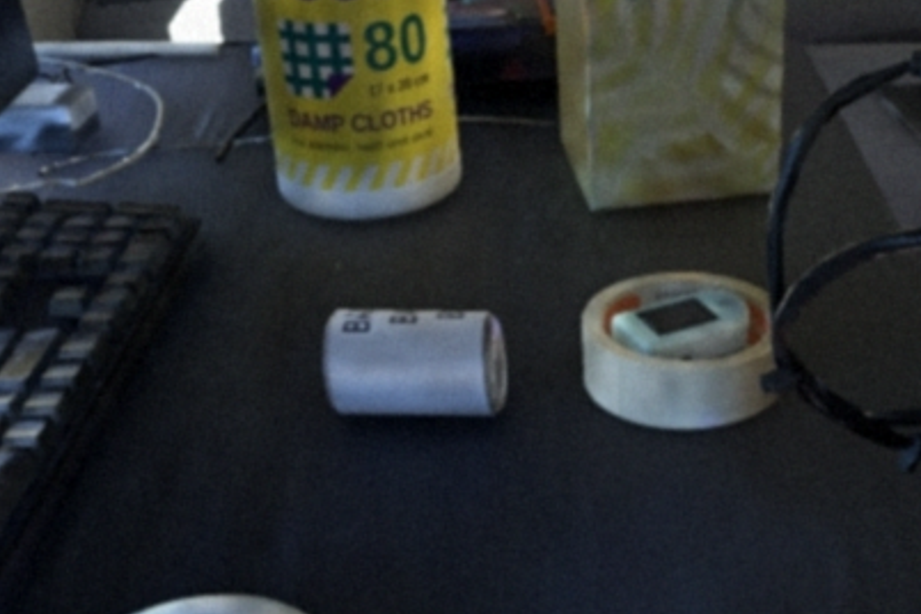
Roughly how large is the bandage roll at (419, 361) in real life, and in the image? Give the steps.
Physical size ≈ 8.3 cm
Edge pixels: (323, 361), (505, 361)
Size in the image = 505 − 323 = 182 px
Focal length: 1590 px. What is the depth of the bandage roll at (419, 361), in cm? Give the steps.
Depth = focal length × physical size ÷ size in the image = 1590 × 8.3 ÷ 182 = 72.5 cm
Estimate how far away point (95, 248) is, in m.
0.797
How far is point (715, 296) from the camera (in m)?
0.732
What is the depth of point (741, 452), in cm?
68.3
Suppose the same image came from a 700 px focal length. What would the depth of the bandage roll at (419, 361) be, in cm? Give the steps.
Depth = focal length × physical size ÷ size in the image = 700 × 8.3 ÷ 182 = 31.9 cm
